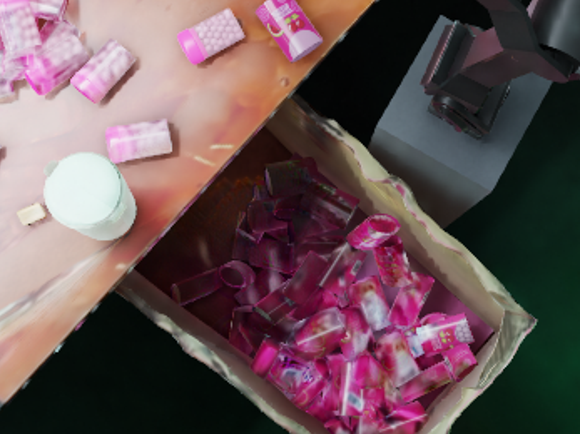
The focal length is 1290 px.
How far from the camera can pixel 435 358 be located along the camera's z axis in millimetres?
1679

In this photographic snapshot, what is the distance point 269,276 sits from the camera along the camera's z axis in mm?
1735

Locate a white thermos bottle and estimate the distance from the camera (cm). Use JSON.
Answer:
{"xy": [92, 206], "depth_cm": 115.7}

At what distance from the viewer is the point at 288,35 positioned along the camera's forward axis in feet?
4.360

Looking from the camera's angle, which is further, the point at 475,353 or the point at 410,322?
the point at 475,353

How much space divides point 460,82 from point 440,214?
502 millimetres

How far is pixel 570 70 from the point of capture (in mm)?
965

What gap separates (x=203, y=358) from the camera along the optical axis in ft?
4.610

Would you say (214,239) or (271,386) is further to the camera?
(214,239)

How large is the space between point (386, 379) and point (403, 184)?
333 millimetres

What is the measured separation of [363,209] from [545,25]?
0.768m

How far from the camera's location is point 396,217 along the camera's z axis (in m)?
1.572

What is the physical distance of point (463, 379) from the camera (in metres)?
1.647

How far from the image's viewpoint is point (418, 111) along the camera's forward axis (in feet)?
4.435

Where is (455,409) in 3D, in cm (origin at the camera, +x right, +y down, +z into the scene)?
(17.7, 20.7, 138.0)

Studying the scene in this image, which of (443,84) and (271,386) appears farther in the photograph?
(271,386)

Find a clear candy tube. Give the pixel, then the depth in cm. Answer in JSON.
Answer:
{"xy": [213, 34], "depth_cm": 133.4}

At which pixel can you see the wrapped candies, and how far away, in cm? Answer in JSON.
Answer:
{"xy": [313, 339], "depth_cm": 163.3}

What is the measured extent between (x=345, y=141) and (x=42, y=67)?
33.5 cm

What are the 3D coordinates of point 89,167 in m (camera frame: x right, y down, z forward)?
(-0.177, -0.044, 1.161)
